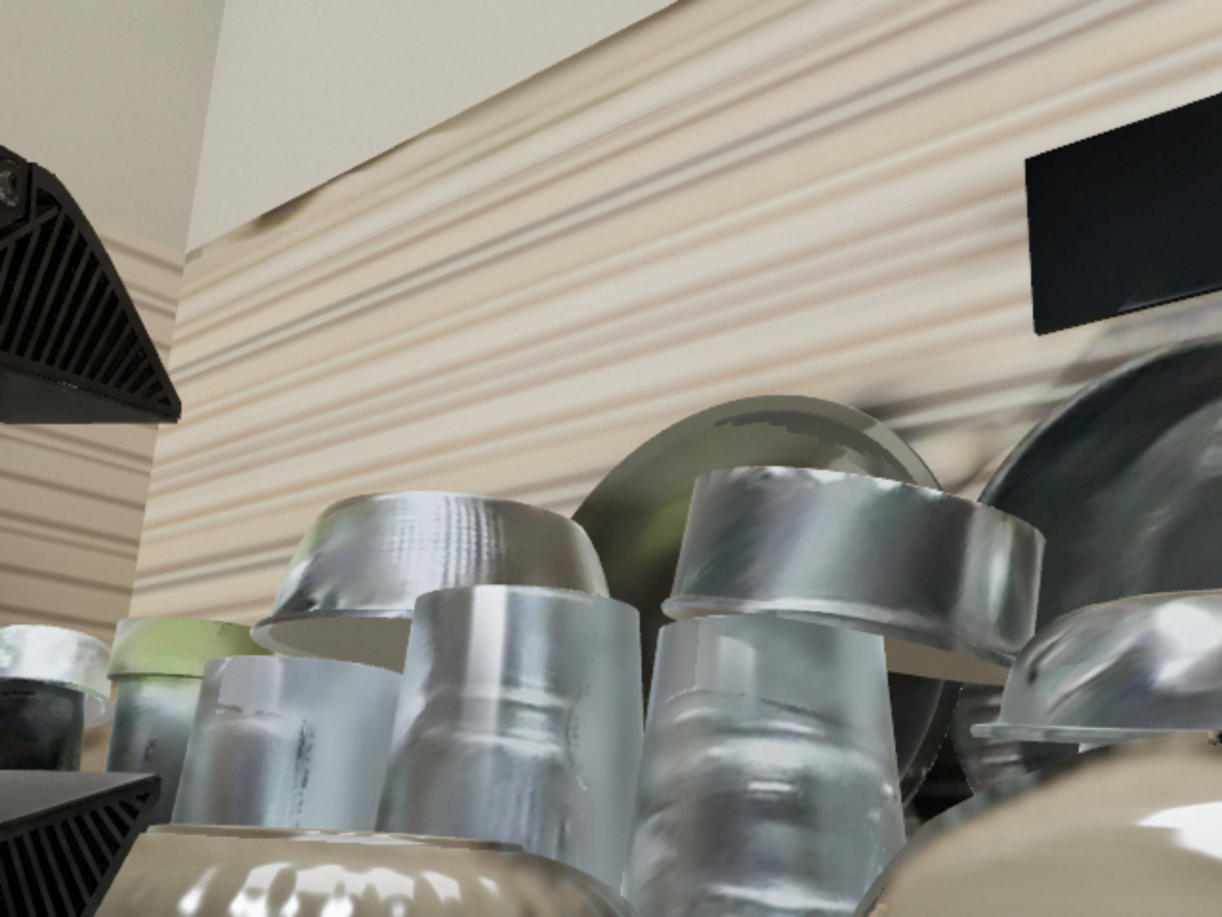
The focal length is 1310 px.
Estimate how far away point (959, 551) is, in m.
0.461
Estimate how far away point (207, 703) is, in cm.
72.4
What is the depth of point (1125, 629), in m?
0.402
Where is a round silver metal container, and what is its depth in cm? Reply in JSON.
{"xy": [936, 577], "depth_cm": 45.6}
